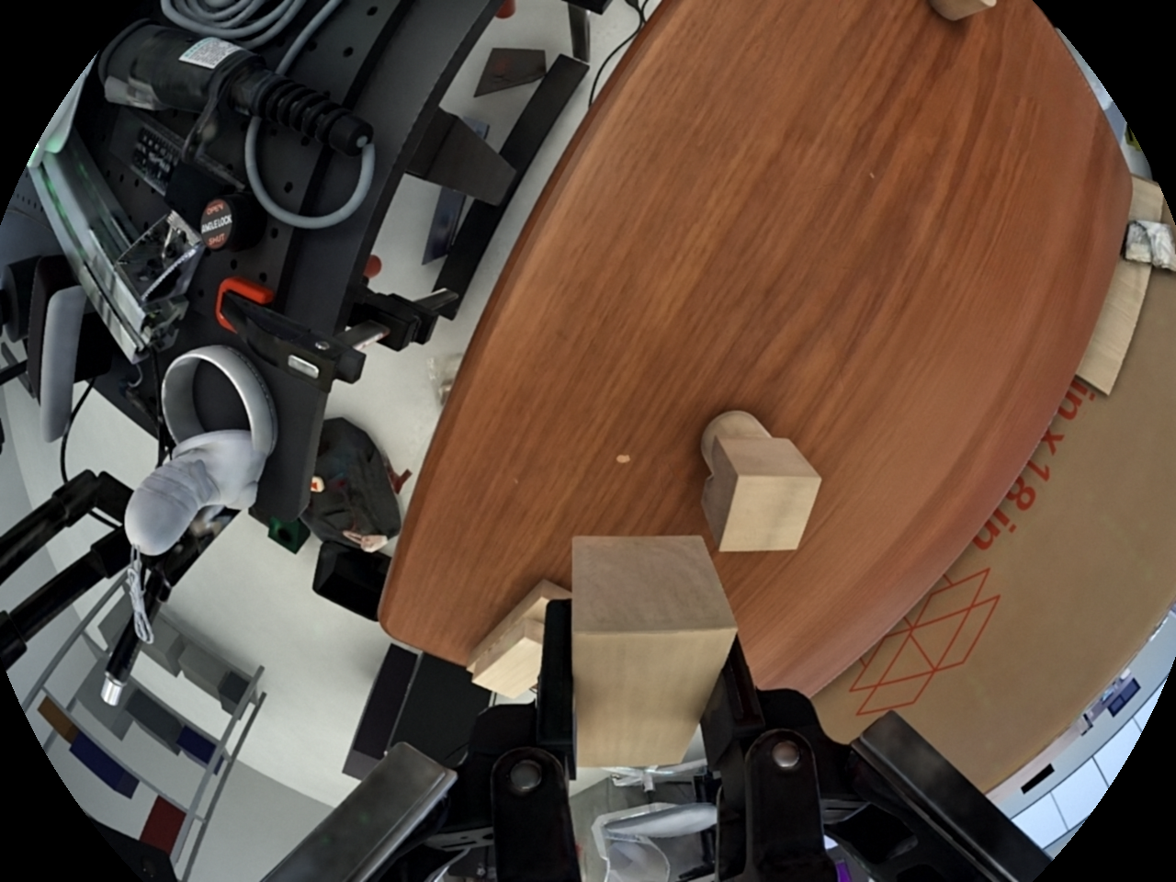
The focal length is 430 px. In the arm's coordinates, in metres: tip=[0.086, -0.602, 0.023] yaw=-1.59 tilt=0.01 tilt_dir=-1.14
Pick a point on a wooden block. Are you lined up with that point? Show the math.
Wooden block: at (745, 485)
Spot straight below the gripper: (613, 446)
Error right in the image ≈ 0.036 m
Error up in the image ≈ 0.017 m, after correcting for the viewing angle (in raw pixels, the point is below the landing spot)
Image right, in the arm's axes = (cos(yaw), sin(yaw)) = (cos(-1.59), sin(-1.59)) = (-0.019, -1.000)
Image up, in the arm's axes = (-sin(yaw), cos(yaw)) = (1.000, -0.019)
Move = error right · image right + error up · image up = 0.036 · (-0.019, -1.000) + 0.017 · (1.000, -0.019) = (0.016, -0.036) m
New position = tip + move = (0.086, -0.602) + (0.016, -0.036) = (0.102, -0.638) m
Length of the move = √(0.016² + (-0.036)²) = 0.039 m
Lined up (within 0.02 m)? 0.039 ≥ 0.02, so no
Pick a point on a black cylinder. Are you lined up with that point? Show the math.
Black cylinder: at (267, 87)
Spot straight below the gripper: (613, 446)
Error right in the image ≈ -0.155 m
Error up in the image ≈ 0.177 m
Image right, in the arm's axes = (cos(yaw), sin(yaw)) = (cos(-1.59), sin(-1.59)) = (-0.019, -1.000)
Image up, in the arm's axes = (-sin(yaw), cos(yaw)) = (1.000, -0.019)
Move = error right · image right + error up · image up = -0.155 · (-0.019, -1.000) + 0.177 · (1.000, -0.019) = (0.180, 0.152) m
New position = tip + move = (0.086, -0.602) + (0.180, 0.152) = (0.266, -0.450) m
Length of the move = √(0.180² + 0.152²) = 0.236 m
Lined up (within 0.02 m)? 0.236 ≥ 0.02, so no
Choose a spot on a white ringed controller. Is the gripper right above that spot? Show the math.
White ringed controller: at (229, 478)
Spot straight below the gripper: (613, 446)
Error right in the image ≈ -0.224 m
Error up in the image ≈ -0.023 m
Image right, in the arm's axes = (cos(yaw), sin(yaw)) = (cos(-1.59), sin(-1.59)) = (-0.019, -1.000)
Image up, in the arm's axes = (-sin(yaw), cos(yaw)) = (1.000, -0.019)
Move = error right · image right + error up · image up = -0.224 · (-0.019, -1.000) + (-0.023) · (1.000, -0.019) = (-0.019, 0.224) m
New position = tip + move = (0.086, -0.602) + (-0.019, 0.224) = (0.067, -0.378) m
Length of the move = √((-0.019)² + 0.224²) = 0.225 m
Lined up (within 0.02 m)? 0.225 ≥ 0.02, so no
